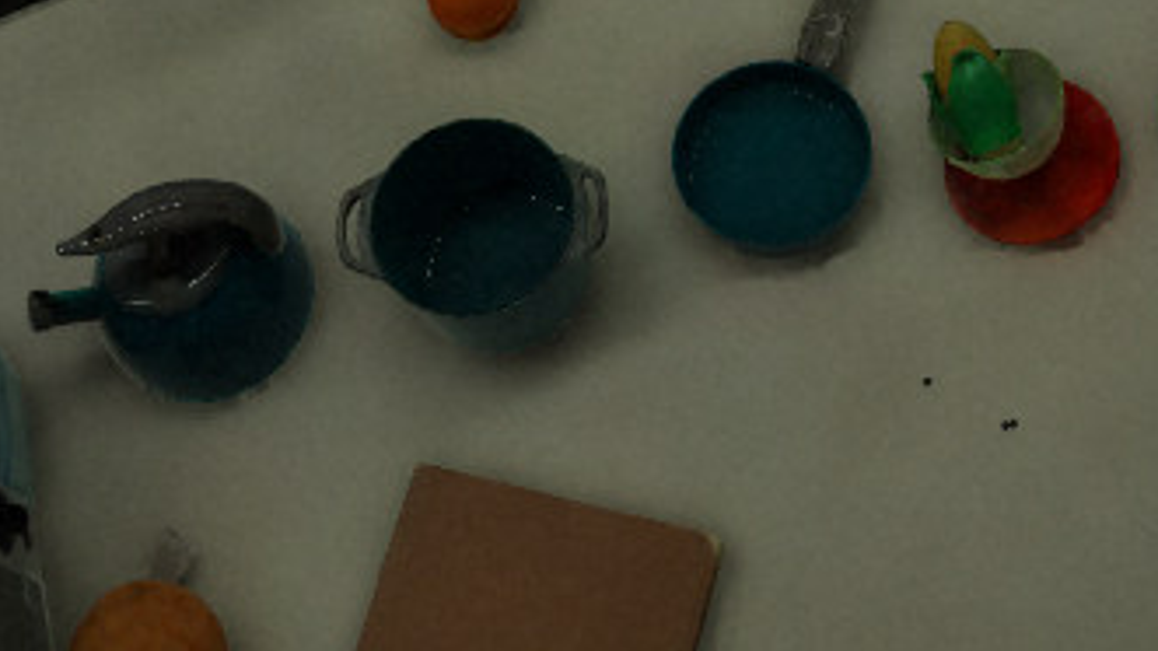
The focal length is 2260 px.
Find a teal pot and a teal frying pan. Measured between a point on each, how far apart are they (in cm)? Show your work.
Teal pot: at (474, 264), depth ≈ 129.3 cm
Teal frying pan: at (774, 194), depth ≈ 128.8 cm
Offset in the image plane ≈ 17.7 cm
Depth offset = 129.3 - 128.8 = 0.5 cm
Straight-line distance = sqrt(offset in the image plane^2 + depth offset^2) = sqrt(17.7^2 + 0.5^2) = 17.7 cm
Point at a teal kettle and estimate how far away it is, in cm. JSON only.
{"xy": [232, 355], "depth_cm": 125.0}
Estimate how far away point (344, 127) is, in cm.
134.1
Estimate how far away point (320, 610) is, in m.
1.225
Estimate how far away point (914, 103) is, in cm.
130.3
